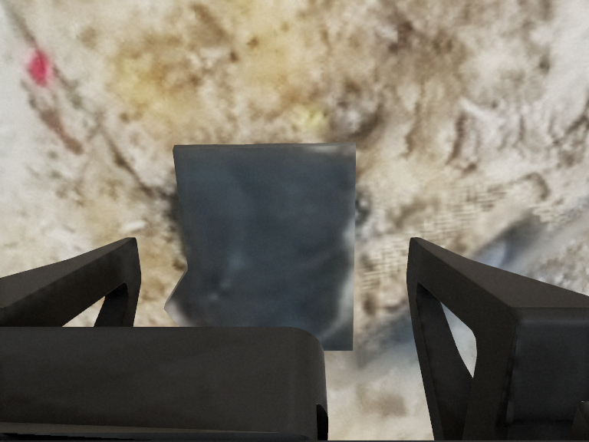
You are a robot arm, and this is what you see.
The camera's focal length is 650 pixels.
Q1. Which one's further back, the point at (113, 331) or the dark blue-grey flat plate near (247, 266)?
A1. dark blue-grey flat plate near (247, 266)

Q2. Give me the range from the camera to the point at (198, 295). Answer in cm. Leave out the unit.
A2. 20.1

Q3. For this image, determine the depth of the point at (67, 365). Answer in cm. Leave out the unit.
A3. 9.7

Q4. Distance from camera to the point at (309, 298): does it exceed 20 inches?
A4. No.

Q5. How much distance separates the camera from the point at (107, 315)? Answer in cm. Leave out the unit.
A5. 16.7

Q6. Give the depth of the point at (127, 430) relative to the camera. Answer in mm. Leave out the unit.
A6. 85

